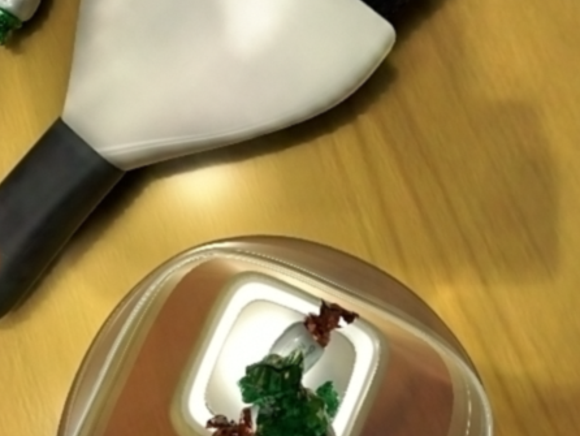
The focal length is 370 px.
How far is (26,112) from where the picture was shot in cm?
18.5

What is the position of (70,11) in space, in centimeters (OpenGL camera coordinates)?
(-11.4, 10.7, -18.7)

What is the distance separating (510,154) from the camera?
0.178m

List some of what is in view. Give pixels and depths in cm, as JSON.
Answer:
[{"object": "wrapped mint", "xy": [294, 423], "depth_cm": 7.1}]

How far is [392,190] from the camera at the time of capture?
0.178 meters

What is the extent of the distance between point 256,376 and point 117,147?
0.408 ft

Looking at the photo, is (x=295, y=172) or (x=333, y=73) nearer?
(x=333, y=73)

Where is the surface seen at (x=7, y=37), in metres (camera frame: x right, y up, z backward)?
(-0.147, 0.094, -0.187)

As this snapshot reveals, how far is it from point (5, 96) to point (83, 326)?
0.404 feet

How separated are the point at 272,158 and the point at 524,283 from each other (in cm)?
13.3

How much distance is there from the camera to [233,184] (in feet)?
0.592

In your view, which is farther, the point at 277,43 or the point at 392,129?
the point at 392,129

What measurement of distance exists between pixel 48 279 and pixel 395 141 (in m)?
0.183

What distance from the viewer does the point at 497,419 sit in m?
0.171

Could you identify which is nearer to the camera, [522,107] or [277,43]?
[277,43]

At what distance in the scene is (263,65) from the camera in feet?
0.523

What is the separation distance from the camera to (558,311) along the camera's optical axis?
0.569ft

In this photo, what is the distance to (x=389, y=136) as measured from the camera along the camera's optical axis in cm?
18.0
